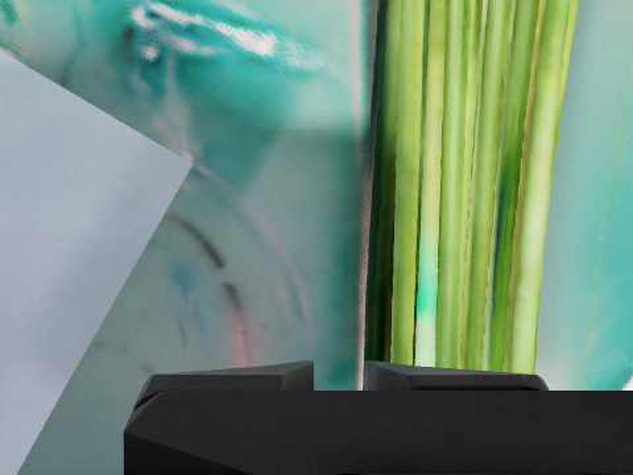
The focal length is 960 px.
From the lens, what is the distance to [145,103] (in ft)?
0.797

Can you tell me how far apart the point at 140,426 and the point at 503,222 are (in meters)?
0.140

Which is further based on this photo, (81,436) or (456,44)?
(81,436)

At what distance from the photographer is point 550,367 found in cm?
25.9

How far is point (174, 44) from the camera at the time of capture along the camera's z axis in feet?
0.784

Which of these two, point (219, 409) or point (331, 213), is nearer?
point (219, 409)

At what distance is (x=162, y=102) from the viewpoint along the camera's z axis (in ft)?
0.796

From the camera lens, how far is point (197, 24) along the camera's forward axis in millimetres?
238

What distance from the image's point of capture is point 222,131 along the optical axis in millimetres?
244

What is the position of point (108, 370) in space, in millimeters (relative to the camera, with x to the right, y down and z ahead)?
(-56, 36, 261)

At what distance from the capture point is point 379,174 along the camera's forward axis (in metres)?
0.238

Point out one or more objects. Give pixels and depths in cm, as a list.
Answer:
- long green stalks [445,310]: 24.0 cm

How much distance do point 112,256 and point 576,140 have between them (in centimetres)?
12.3

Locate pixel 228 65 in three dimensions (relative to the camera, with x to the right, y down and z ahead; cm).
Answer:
(-2.2, -4.3, 24.0)

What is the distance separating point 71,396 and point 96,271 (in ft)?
0.121

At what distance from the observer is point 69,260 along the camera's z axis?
0.253 meters

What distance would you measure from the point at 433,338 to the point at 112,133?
0.317 ft

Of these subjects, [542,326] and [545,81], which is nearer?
[545,81]
